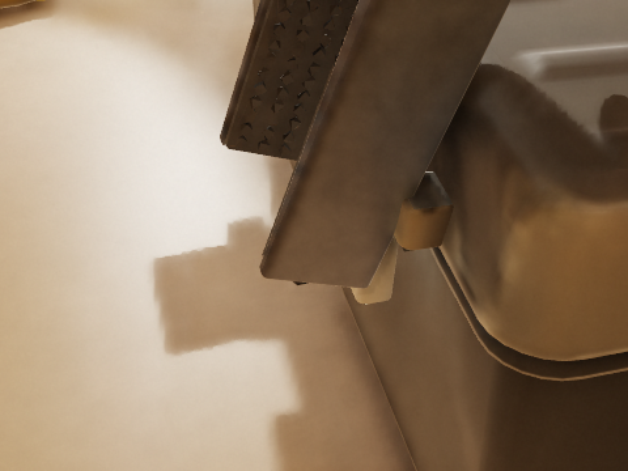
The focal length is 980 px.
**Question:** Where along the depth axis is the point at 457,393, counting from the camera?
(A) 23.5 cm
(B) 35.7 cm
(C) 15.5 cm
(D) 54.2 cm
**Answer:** A

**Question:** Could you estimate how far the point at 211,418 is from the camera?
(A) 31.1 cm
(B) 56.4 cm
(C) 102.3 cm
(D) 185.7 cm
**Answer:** A

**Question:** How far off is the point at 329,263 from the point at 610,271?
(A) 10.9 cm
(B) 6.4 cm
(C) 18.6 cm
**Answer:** B

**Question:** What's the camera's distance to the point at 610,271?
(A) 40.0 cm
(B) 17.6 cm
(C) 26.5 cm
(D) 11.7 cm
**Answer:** B

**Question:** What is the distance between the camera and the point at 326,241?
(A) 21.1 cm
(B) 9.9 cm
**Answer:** A

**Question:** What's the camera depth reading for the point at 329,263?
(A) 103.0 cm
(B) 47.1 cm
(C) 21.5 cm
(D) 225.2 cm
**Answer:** C

